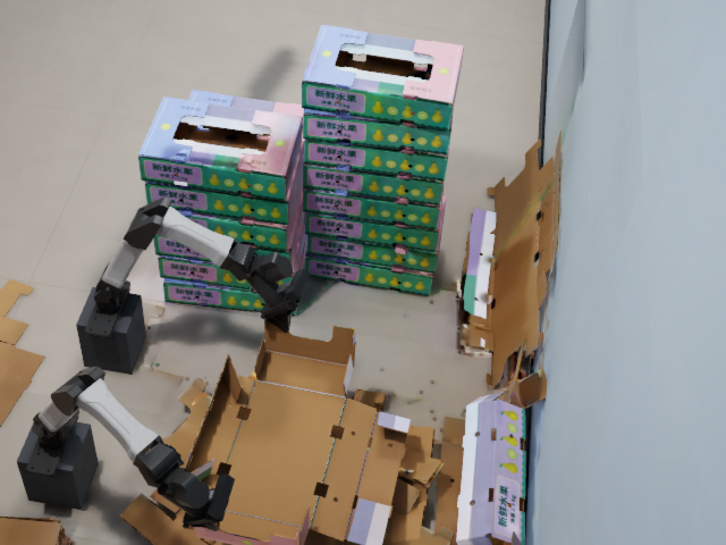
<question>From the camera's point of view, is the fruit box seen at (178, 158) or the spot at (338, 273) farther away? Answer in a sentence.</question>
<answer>It's the spot at (338, 273).</answer>
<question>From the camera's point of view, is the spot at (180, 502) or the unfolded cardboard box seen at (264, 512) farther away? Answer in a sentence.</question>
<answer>It's the unfolded cardboard box seen at (264, 512).</answer>
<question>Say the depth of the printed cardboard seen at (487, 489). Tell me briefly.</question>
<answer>8.5 ft or so.</answer>
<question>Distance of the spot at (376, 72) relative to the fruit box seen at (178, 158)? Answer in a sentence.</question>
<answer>My estimate is 2.0 ft.</answer>
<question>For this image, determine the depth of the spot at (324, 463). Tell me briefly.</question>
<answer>About 8.8 ft.</answer>
